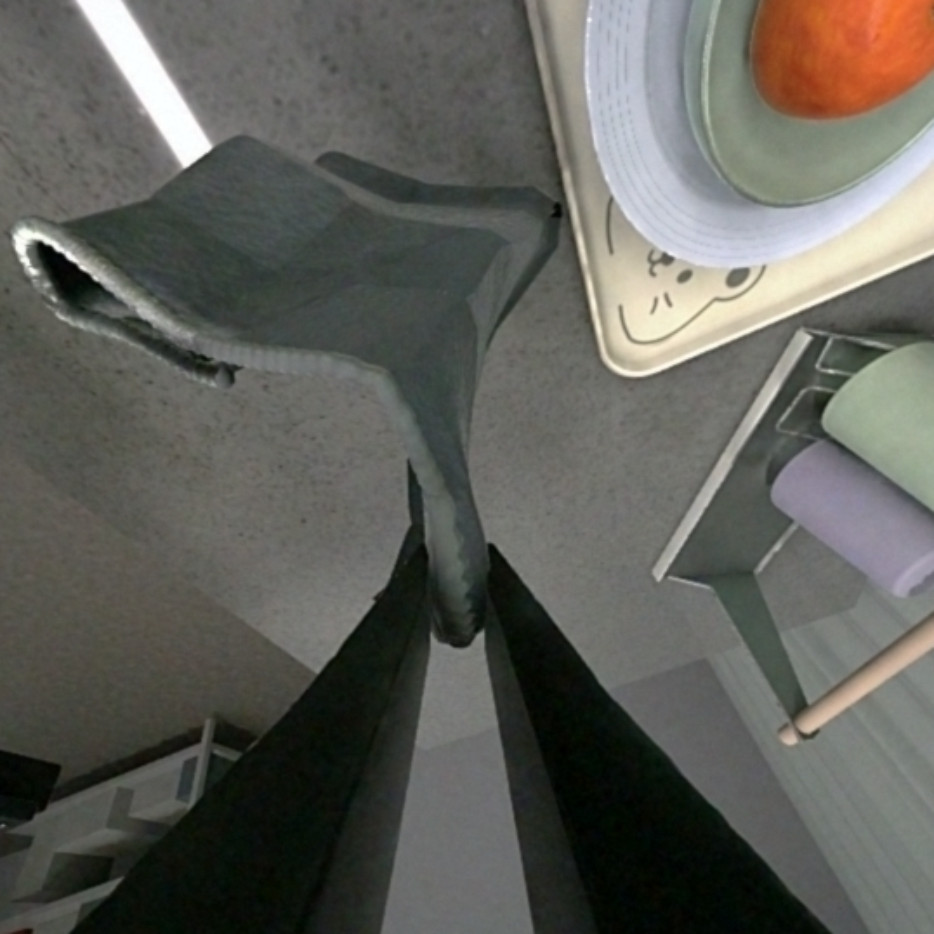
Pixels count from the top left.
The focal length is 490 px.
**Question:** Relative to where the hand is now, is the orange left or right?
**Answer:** right

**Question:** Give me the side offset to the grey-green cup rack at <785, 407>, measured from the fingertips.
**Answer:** 27.1 cm right

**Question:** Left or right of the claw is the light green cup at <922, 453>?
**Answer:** right

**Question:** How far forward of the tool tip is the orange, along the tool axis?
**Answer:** approx. 18.4 cm

